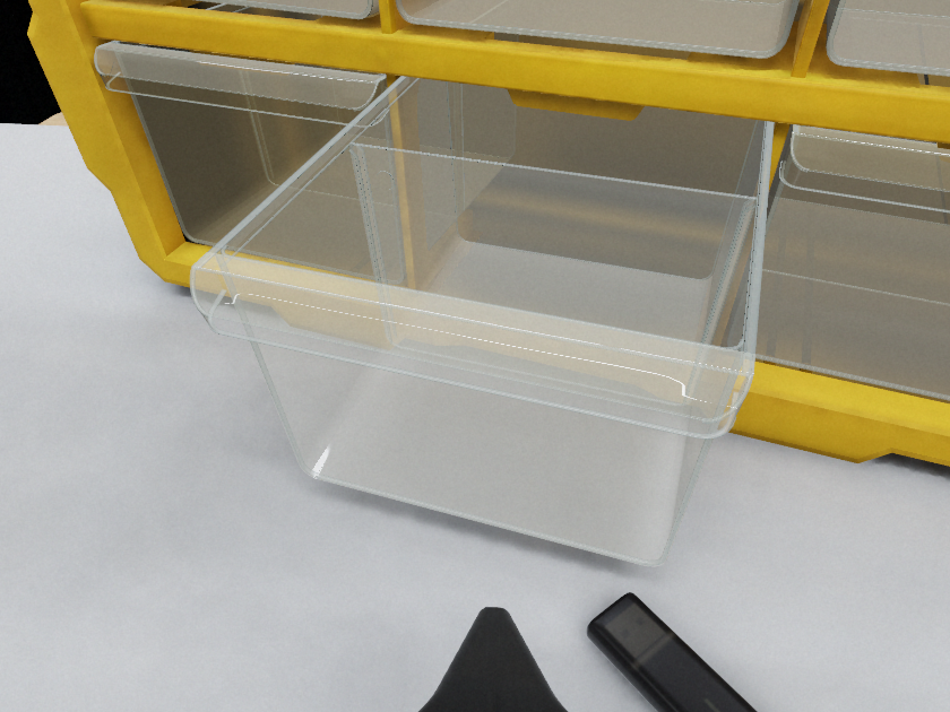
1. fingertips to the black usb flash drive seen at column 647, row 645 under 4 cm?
No.
